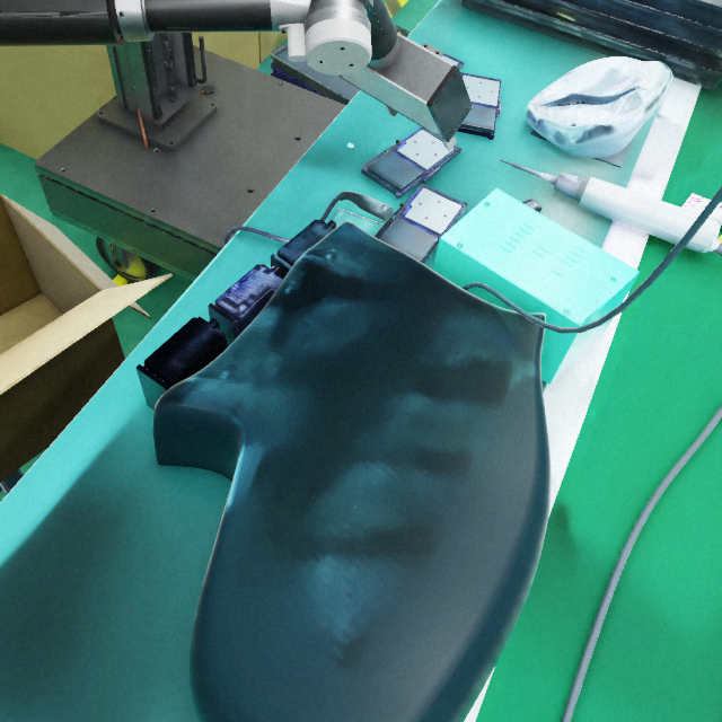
Prompt: how far away is the point at [528, 680] from the camera in this shot
Response: about 572 millimeters

Prompt: Am I right that the electric screwdriver at [674, 226] is closer to the camera than the black tray at [651, 17], or not? Yes or no?
Response: yes

Prompt: How far into the scene is the clear plastic bag at [609, 82], counting from the camera?
Response: about 935 millimeters

Prompt: The point at [255, 628] — depth?
Response: about 468 millimeters

Prompt: How much distance separates the camera from the point at [451, 709]?
Response: about 444 millimeters

